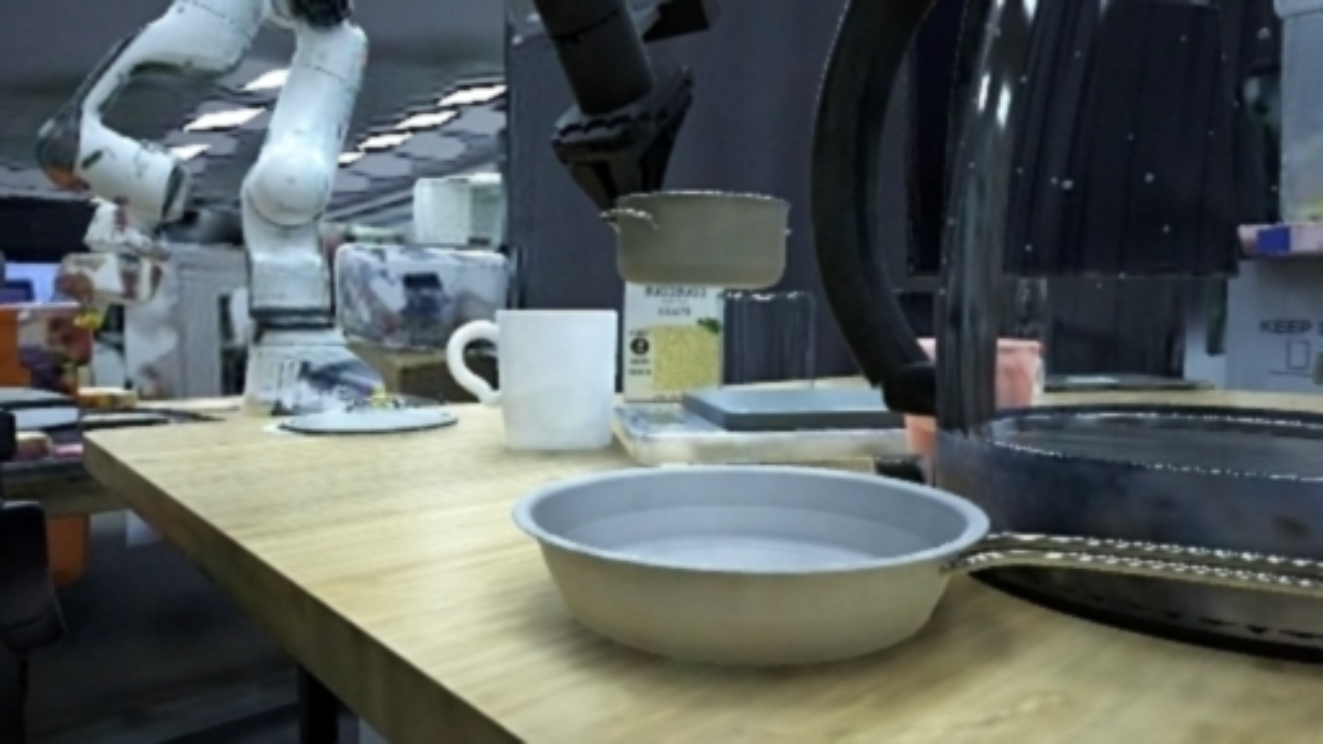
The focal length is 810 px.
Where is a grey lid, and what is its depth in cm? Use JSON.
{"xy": [378, 424], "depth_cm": 55.3}
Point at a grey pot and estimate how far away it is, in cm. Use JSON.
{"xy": [711, 236], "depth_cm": 49.8}
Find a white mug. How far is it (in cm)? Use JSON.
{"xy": [551, 393], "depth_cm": 46.0}
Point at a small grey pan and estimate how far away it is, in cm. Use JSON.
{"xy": [660, 533], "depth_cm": 26.3}
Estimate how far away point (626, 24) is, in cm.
52.0
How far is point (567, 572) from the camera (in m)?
0.186
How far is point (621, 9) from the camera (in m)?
0.515
